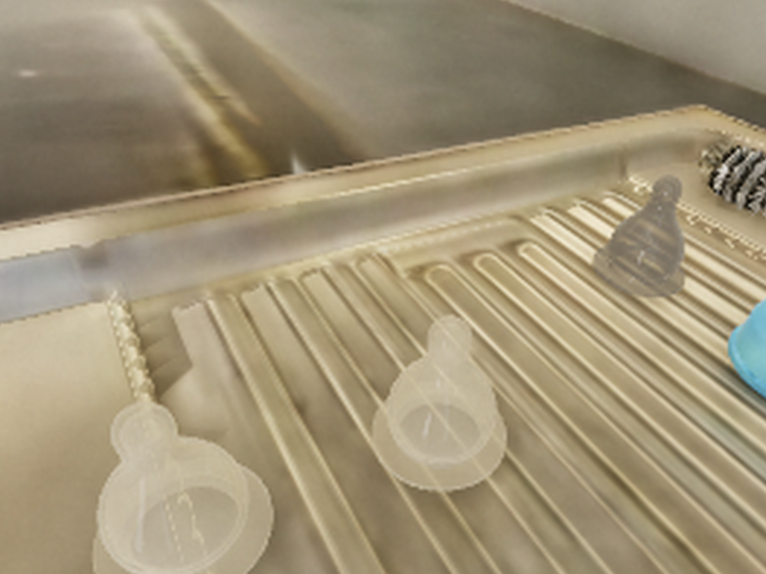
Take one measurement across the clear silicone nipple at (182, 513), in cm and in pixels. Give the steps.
Actual size: about 3.6 cm
Opposite edges: (99, 499), (270, 528)
Apparent size = sqrt((270 - 99)^2 + (528 - 499)^2) = 173 px
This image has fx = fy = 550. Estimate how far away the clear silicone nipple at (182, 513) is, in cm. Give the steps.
Distance from the camera = focal length * actual size / apparent size = 550 * 3.6 / 173 = 11.4 cm
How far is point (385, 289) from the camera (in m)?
0.21
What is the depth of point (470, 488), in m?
0.15
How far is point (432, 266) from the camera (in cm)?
22.3
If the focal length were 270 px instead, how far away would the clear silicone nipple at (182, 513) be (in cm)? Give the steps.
Distance from the camera = focal length * actual size / apparent size = 270 * 3.6 / 173 = 5.6 cm
